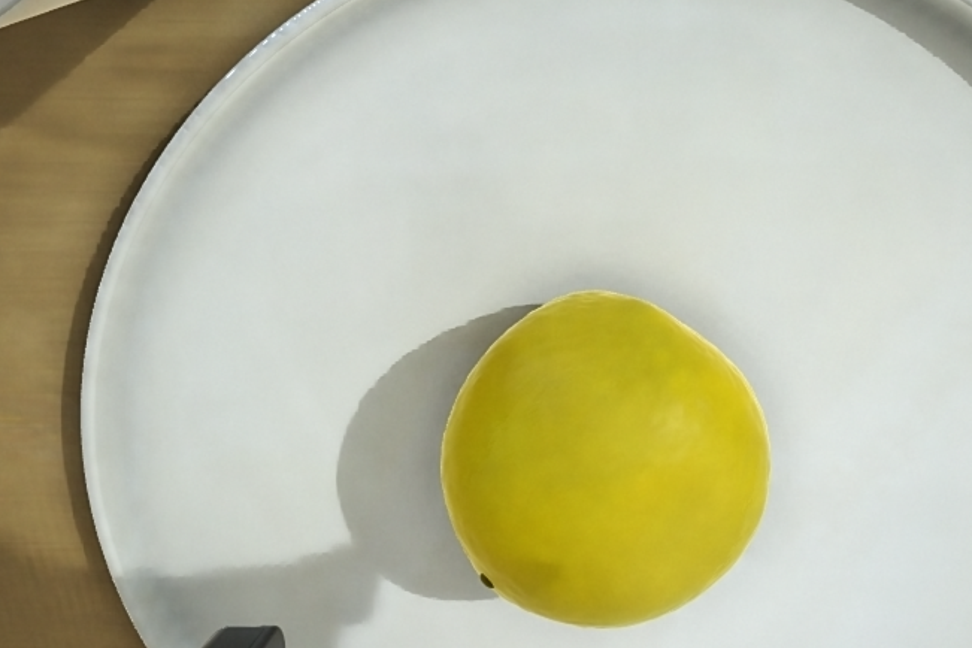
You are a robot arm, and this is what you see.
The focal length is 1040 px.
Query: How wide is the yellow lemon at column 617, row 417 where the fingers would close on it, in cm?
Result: 6.7 cm
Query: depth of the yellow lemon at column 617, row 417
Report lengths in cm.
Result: 19.5 cm
